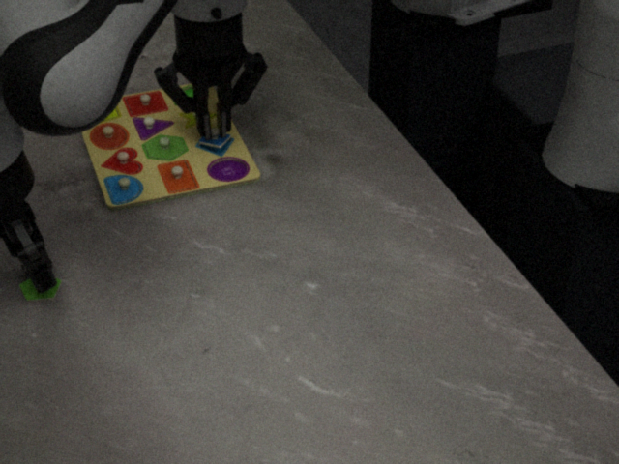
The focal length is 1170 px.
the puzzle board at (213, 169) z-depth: 136 cm
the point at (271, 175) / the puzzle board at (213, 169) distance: 7 cm
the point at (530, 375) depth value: 111 cm
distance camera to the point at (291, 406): 107 cm
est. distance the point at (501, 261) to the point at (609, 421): 24 cm
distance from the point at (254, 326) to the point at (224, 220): 17 cm
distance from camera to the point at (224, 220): 129 cm
